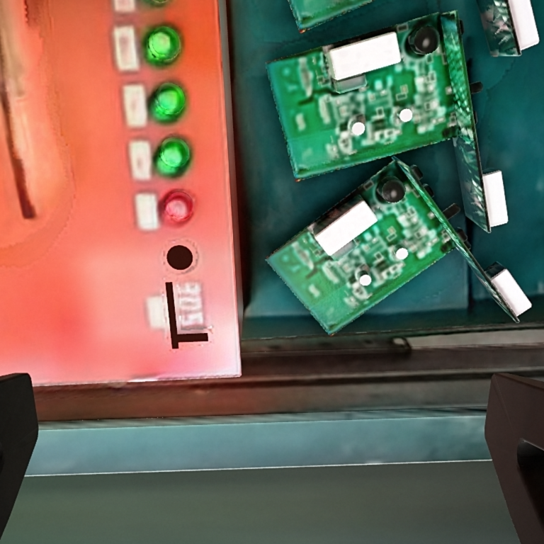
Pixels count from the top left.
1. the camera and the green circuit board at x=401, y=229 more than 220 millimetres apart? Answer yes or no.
Yes.
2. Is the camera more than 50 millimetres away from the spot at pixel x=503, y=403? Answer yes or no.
Yes.
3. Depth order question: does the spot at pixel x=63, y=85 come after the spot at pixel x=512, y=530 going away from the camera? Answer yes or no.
No.
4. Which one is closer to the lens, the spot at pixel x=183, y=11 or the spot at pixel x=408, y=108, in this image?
The spot at pixel x=183, y=11.
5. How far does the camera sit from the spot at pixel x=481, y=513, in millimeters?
326 millimetres.
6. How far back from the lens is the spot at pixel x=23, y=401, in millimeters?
110 millimetres.
